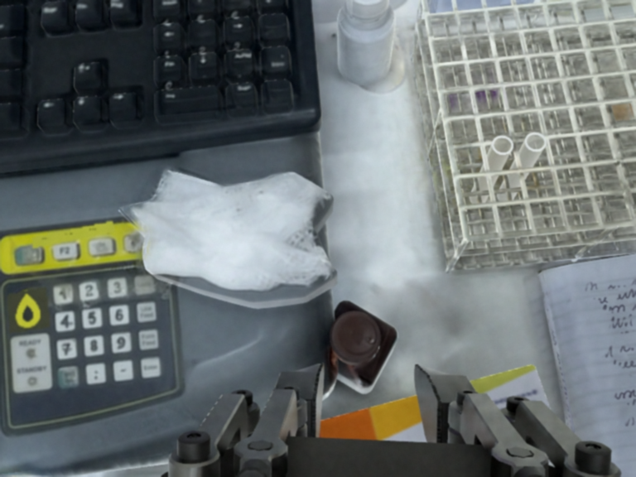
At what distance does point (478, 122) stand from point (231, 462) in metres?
0.278

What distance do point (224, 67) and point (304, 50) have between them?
44 mm

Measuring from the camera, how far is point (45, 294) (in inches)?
13.04

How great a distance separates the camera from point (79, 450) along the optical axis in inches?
12.69

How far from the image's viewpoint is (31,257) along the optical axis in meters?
0.334

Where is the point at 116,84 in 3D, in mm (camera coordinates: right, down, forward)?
(-108, -83, 326)

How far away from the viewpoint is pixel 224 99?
322mm

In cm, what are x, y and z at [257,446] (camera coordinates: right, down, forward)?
(-1.2, 4.2, 12.3)

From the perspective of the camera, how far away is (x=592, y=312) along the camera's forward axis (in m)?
0.370

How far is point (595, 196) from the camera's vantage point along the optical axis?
0.339 metres

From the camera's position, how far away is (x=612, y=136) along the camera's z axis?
0.349 metres

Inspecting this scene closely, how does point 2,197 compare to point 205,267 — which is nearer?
point 205,267

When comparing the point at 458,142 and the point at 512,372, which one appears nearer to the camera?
the point at 512,372

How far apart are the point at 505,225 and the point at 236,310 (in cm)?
19.5

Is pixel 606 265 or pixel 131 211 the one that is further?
pixel 606 265

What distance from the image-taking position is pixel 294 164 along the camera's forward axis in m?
0.329

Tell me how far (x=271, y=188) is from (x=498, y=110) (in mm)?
172
